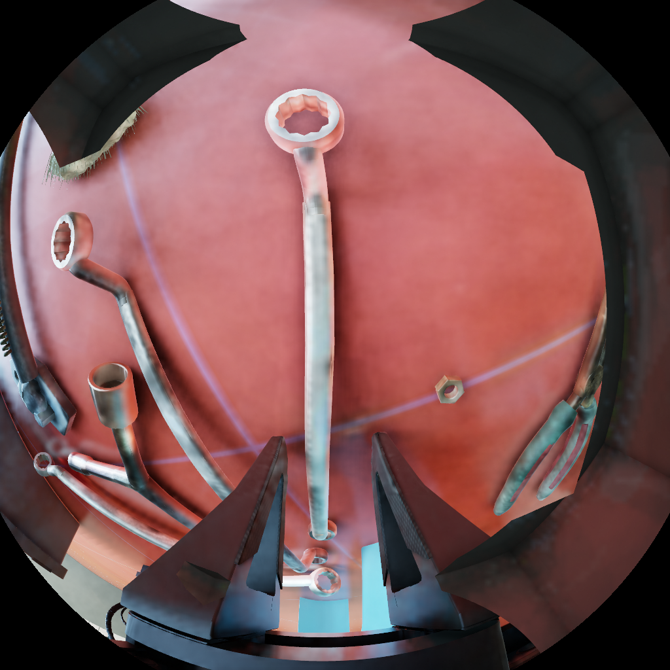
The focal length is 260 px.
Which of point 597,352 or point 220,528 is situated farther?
point 597,352

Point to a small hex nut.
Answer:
(441, 387)

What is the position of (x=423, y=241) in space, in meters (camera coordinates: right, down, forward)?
(0.027, -0.029, 0.074)

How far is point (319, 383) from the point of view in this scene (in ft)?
0.259

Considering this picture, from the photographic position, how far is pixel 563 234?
0.071m

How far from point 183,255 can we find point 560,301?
0.480 ft

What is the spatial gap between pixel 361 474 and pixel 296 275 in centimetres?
9.3

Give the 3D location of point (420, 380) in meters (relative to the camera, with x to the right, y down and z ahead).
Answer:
(0.032, 0.017, 0.092)

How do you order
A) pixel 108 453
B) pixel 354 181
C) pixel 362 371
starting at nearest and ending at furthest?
pixel 354 181 < pixel 362 371 < pixel 108 453

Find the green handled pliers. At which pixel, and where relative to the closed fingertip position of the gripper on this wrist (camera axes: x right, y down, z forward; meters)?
[584, 415], offset (0.144, 0.002, -0.004)

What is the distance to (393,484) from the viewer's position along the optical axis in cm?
6.5

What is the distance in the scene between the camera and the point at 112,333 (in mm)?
83

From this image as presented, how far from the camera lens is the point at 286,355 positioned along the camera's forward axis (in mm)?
87

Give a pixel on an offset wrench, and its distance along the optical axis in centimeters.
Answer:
(74, 248), 4.8 centimeters

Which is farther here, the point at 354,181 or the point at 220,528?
the point at 354,181

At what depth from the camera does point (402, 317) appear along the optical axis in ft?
0.273

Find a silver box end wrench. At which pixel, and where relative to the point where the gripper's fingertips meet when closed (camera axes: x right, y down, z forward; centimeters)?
(313, 195), offset (-0.3, -8.1, -3.5)

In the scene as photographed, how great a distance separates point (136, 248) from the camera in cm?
7.1

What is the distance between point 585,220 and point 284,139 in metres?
0.122

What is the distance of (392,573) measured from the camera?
6.3cm
